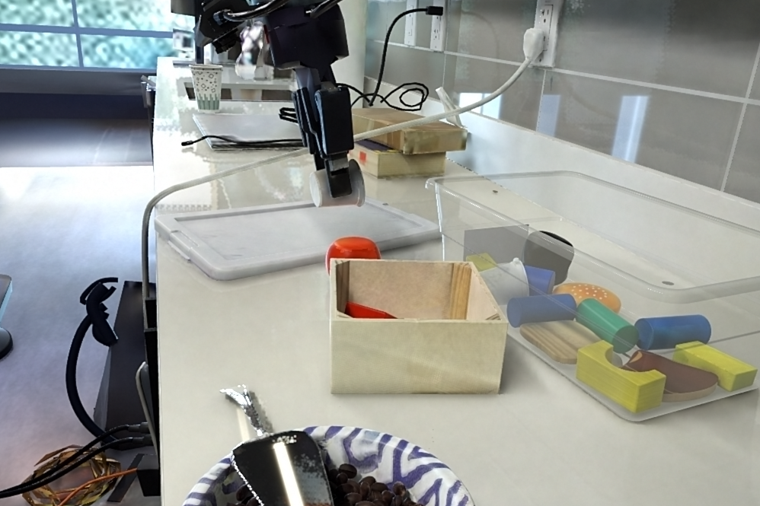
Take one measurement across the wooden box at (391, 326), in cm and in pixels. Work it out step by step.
Actual size ≈ 13.2 cm
Edge pixels: (329, 326), (507, 326)
Size in pixels = 507 - 329 = 178 px
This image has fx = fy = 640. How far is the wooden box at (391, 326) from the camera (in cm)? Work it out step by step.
Distance = focal length * actual size / size in pixels = 640 * 13.2 / 178 = 47.5 cm
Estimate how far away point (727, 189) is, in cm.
71.5
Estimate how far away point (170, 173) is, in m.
1.12
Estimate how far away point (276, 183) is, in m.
1.09
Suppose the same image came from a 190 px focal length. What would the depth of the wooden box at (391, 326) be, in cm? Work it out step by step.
Distance = focal length * actual size / size in pixels = 190 * 13.2 / 178 = 14.1 cm
